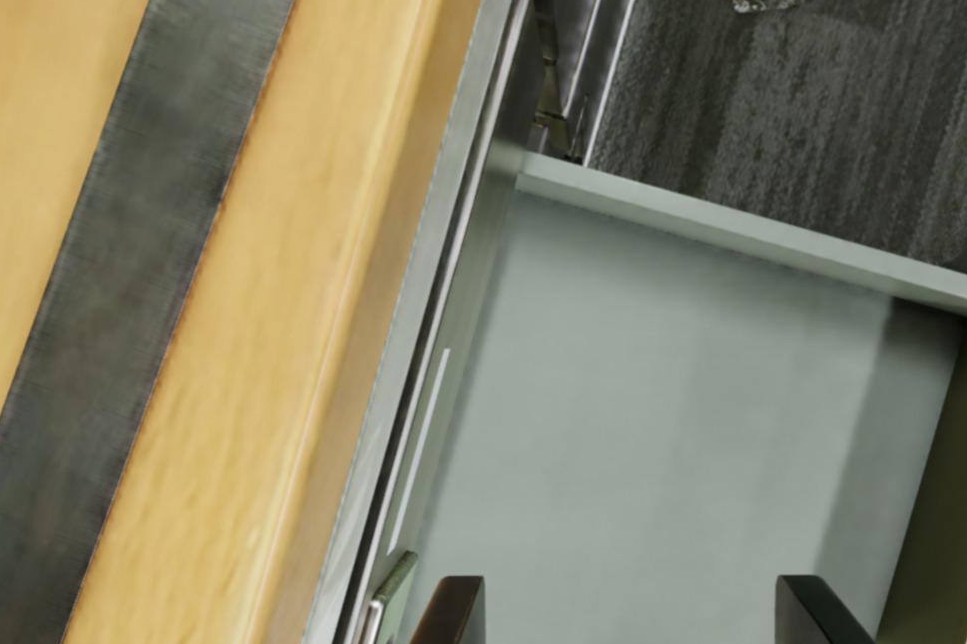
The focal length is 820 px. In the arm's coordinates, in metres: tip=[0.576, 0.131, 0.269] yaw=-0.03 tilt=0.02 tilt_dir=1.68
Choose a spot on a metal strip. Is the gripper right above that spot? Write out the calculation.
Metal strip: at (103, 398)
Spot straight below the gripper: (600, 411)
Gap right in the image ≈ -0.098 m
Gap up in the image ≈ 0.033 m
Image right, in the arm's axes = (cos(yaw), sin(yaw)) = (cos(-0.03), sin(-0.03)) = (1.000, -0.030)
Image up, in the arm's axes = (-sin(yaw), cos(yaw)) = (0.030, 1.000)
Move = gap right * image right + gap up * image up = -0.098 * (1.000, -0.030) + 0.033 * (0.030, 1.000) = (-0.097, 0.036) m
Goal = tip + move = (0.576, 0.131) + (-0.097, 0.036) = (0.479, 0.167) m
Distance to move = sqrt((-0.097)^2 + 0.036^2) = 0.103 m
Lined up (within 0.02 m)? 0.103 >= 0.02, so no
